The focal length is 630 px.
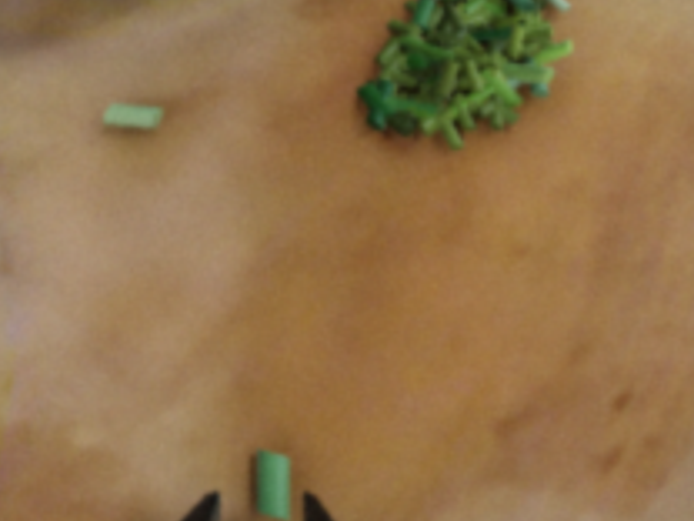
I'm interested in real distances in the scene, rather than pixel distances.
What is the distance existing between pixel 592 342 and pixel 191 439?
102 mm

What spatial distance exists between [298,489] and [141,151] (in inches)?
3.79

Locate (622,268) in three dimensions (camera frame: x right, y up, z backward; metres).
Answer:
(0.076, -0.005, -0.165)

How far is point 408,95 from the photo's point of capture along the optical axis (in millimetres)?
172

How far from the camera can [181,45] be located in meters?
0.175

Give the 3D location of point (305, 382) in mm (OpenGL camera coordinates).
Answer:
(-9, -29, -149)

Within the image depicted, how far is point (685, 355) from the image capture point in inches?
6.22

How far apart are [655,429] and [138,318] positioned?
135 millimetres

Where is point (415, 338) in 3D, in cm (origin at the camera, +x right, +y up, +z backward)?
(1.7, -1.9, -15.5)

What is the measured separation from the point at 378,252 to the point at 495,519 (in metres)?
0.073

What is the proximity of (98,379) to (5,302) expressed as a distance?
0.033 meters

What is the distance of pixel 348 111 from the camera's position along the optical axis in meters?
0.172

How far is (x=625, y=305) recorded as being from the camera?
161 millimetres

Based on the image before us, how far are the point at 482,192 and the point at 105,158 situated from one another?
103mm

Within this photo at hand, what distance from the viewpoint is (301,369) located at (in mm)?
150

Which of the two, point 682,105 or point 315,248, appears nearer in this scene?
point 315,248

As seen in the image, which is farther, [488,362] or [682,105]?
[682,105]

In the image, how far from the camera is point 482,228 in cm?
16.5

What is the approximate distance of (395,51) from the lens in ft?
0.581

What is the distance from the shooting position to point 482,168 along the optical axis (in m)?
0.170
